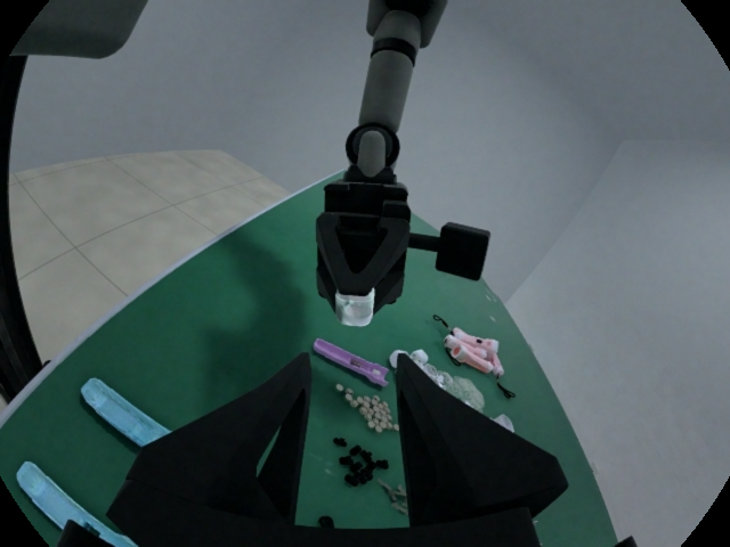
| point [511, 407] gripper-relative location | Right by 26 centimetres, down by 30 centimetres and forward by 20 centimetres. |
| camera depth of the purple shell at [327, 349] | 30 centimetres. |
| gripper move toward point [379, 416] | Right by 2 centimetres, down by 15 centimetres and forward by 9 centimetres. |
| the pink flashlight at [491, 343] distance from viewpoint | 48 centimetres. |
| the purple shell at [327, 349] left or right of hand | Left. |
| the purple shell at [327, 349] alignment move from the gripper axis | Left by 3 centimetres and down by 11 centimetres. |
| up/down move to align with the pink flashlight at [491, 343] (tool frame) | Down by 23 centimetres. |
